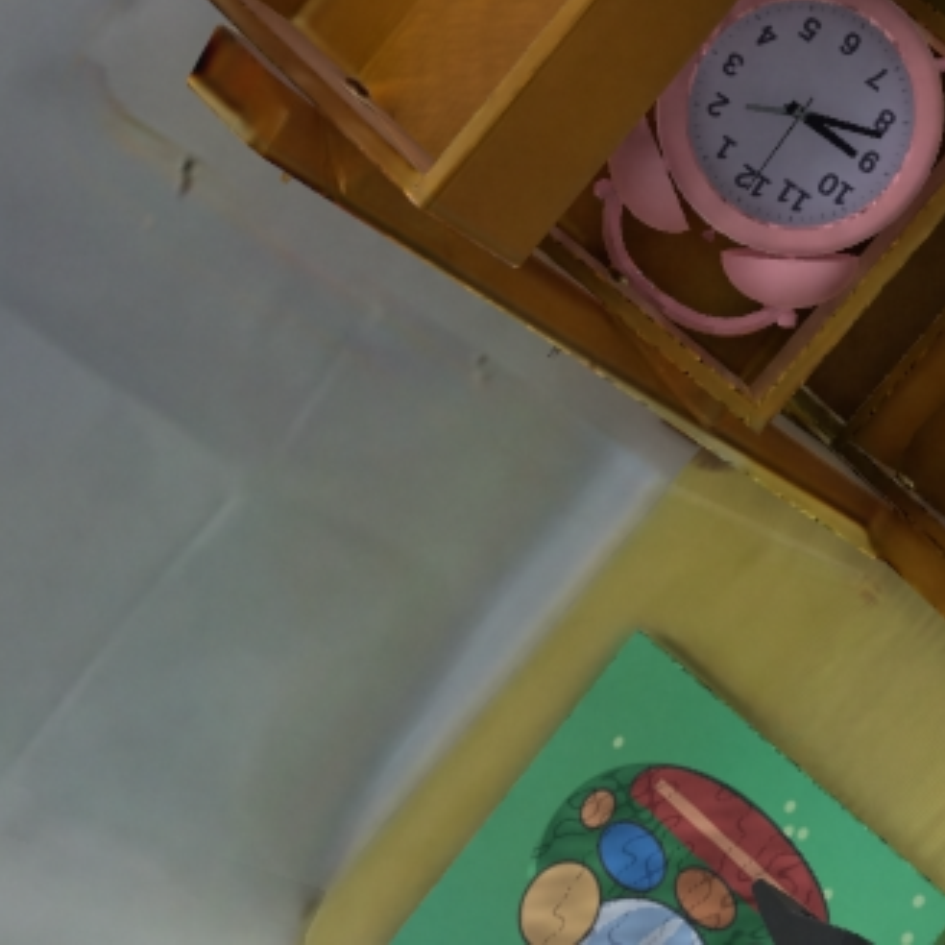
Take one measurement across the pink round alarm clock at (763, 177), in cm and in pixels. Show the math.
Actual span ≈ 12.4 cm
Endpoints: (657, 308), (901, 9)
Span in the image = √((901 − 657)² + (308 − 9)²) = 386 px
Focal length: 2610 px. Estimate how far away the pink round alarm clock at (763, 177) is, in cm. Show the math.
Depth = focal length × actual span ÷ span in the image = 2610 × 12.4 ÷ 386 = 83.8 cm
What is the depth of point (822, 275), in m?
0.833
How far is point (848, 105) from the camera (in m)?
0.829
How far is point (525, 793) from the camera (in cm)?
107.1
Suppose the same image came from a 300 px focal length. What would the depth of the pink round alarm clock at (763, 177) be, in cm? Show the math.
Depth = focal length × actual span ÷ span in the image = 300 × 12.4 ÷ 386 = 9.6 cm
